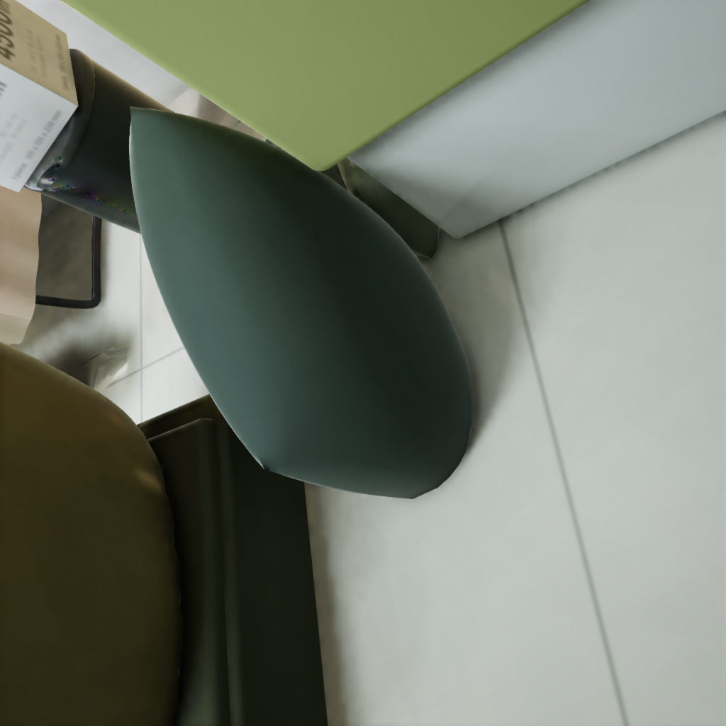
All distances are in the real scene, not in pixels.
Q: distance between the spot at (2,538) and the spot at (147,546)? No need to be exact. Say it as you would aloud.
=> Twelve centimetres
Where along the depth axis is the spot at (19,93), counting from the camera? No need to be exact. Say it as you would aloud.
=> Fifty-six centimetres
What is the Euclidean distance between the spot at (392,678) and the spot at (410,472)? No need to be exact. Say it as you would aloud.
=> Twenty-one centimetres
How far does the spot at (2,538) lie from the point of view of this shot? No need to be exact. Say it as you would aloud.
=> Thirty-nine centimetres
